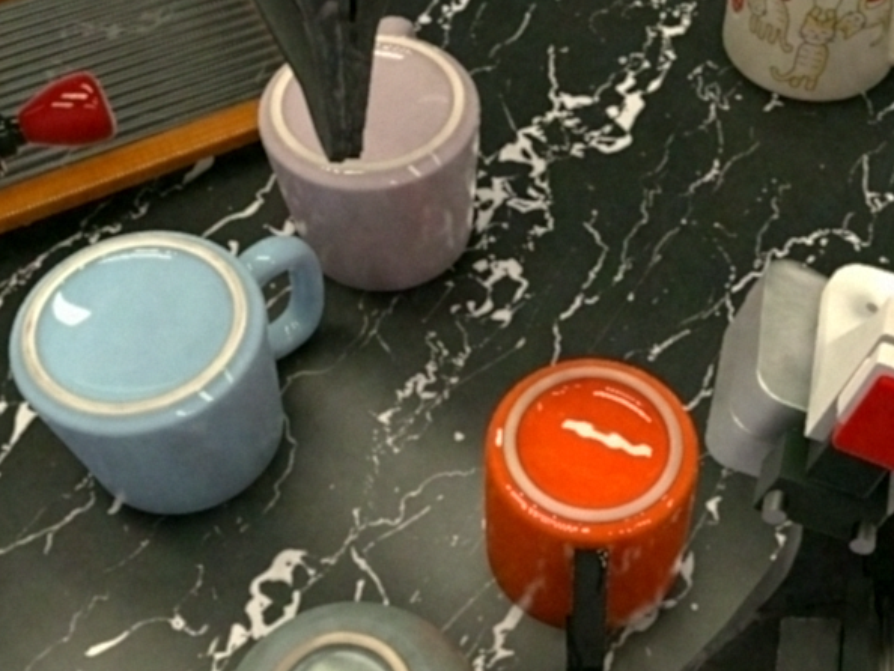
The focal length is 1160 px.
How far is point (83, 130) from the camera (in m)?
0.589
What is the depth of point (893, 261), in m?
0.606
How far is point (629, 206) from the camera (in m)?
0.624
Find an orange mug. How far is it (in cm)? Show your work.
Pixel: (605, 512)
Edges: (485, 526), (687, 526)
Size in the image = 687 − 485 = 202 px
True size ≈ 8.2 cm
Distance = focal length × true size / size in the image = 1160 × 8.2 / 202 = 47.1 cm
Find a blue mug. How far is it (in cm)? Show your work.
Pixel: (118, 360)
Edges: (162, 512), (169, 233)
Size in the image = √((169 − 162)² + (512 − 233)²) = 279 px
True size ≈ 12.3 cm
Distance = focal length × true size / size in the image = 1160 × 12.3 / 279 = 51.1 cm
